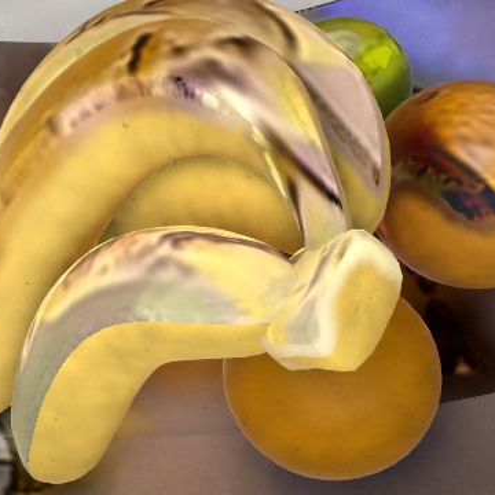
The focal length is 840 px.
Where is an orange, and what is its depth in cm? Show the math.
Location: (470, 206)
Opposite edges: (474, 288), (490, 79)
Size in the image = √((490 − 474)² + (288 − 79)²) = 210 px
True size ≈ 6.5 cm
Distance = focal length × true size ÷ size in the image = 840 × 6.5 ÷ 210 = 26.0 cm
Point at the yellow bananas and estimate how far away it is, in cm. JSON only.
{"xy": [176, 183], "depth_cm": 23.8}
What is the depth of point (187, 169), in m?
0.23
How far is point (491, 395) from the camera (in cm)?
25.9
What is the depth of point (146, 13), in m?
0.25
